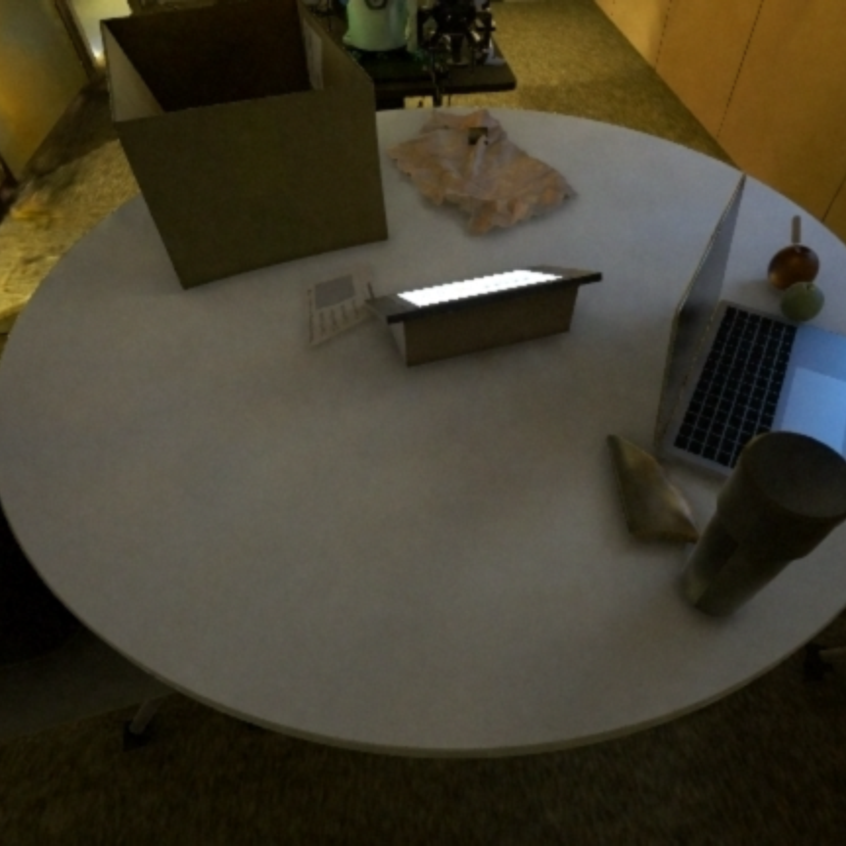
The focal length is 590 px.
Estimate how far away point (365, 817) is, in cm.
109.3
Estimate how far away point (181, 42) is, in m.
1.091
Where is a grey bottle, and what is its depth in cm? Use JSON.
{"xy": [801, 494], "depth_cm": 44.4}
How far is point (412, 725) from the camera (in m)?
0.539
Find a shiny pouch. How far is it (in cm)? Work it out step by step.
Position in the image: (647, 514)
Endpoints: (618, 499), (673, 483)
Apparent span = sqrt((673 - 618)**2 + (499 - 483)**2) = 57 px
Physical span ~ 6.7 cm
Depth = focal length * physical span / apparent span = 590 * 6.7 / 57 = 69.4 cm
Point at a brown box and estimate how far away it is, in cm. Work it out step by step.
Position in the image: (253, 114)
Endpoints: (126, 156), (375, 123)
Apparent span = sqrt((375 - 126)**2 + (156 - 123)**2) = 251 px
Physical span ~ 35.0 cm
Depth = focal length * physical span / apparent span = 590 * 35.0 / 251 = 82.3 cm
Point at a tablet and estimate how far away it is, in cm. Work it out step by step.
Position in the image: (435, 324)
Endpoints: (391, 332), (577, 295)
Apparent span = sqrt((577 - 391)**2 + (332 - 295)**2) = 190 px
Physical span ~ 27.0 cm
Depth = focal length * physical span / apparent span = 590 * 27.0 / 190 = 83.8 cm
